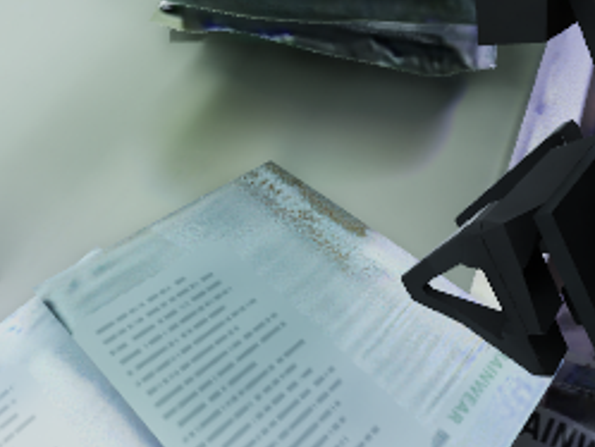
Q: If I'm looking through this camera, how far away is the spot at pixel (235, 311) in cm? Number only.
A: 30.4
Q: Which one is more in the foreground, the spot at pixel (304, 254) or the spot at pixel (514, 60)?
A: spot at pixel (304, 254)
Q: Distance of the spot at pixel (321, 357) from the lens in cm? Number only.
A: 27.6
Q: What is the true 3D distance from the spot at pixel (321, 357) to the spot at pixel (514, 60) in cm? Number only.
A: 33.8
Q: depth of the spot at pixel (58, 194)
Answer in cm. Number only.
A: 42.4
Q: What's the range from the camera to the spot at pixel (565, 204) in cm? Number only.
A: 12.0
